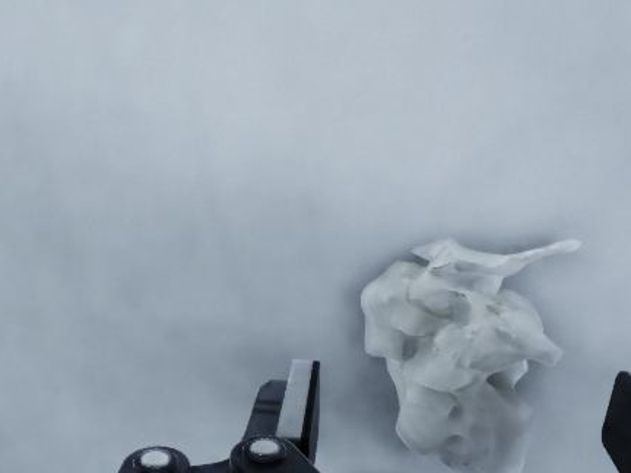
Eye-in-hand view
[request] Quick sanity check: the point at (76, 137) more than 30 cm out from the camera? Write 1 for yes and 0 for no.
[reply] 0
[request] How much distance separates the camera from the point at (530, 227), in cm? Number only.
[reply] 16.8
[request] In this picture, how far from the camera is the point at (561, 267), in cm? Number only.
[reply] 17.3
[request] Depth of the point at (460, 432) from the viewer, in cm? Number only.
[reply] 15.8
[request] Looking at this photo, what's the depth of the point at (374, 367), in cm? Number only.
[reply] 19.3
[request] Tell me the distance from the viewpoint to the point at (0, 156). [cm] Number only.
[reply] 17.0
